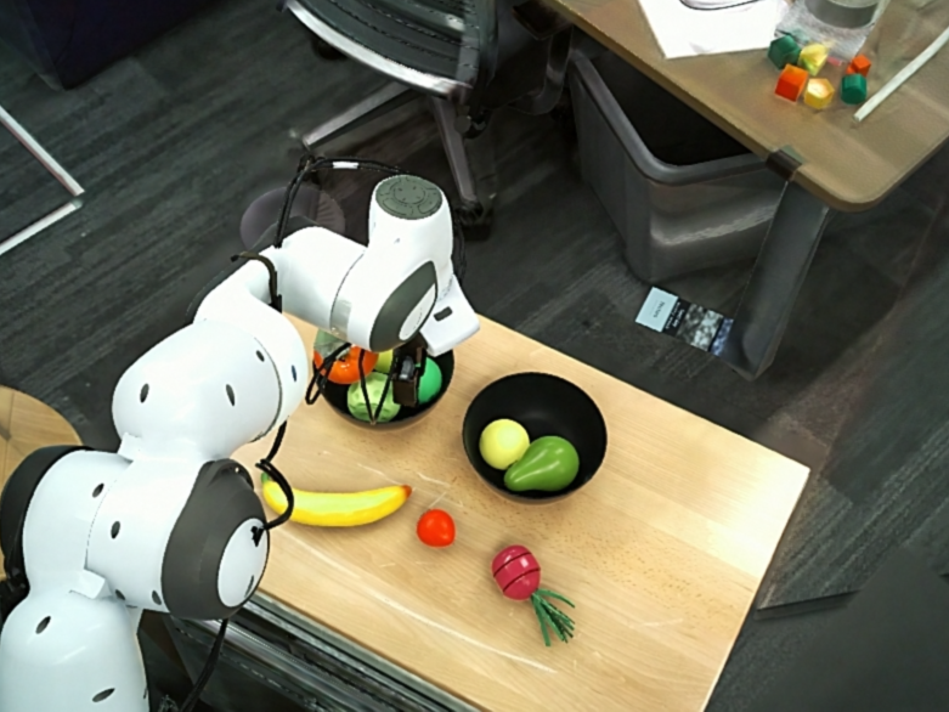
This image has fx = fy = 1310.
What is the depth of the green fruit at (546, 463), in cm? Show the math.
Real span ~ 7.6 cm
Opposite edges: (515, 463), (579, 463)
Span in the image = 579 - 515 = 64 px
Depth = focal length * real span / span in the image = 1310 * 7.6 / 64 = 155.6 cm
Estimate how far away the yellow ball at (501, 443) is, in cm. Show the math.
Real span ~ 5.9 cm
Opposite edges: (485, 460), (520, 425)
Span in the image = sqrt((520 - 485)**2 + (460 - 425)**2) = 49 px
Depth = focal length * real span / span in the image = 1310 * 5.9 / 49 = 157.7 cm
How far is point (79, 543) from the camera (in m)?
0.975
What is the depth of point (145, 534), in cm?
96.0
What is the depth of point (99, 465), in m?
1.006
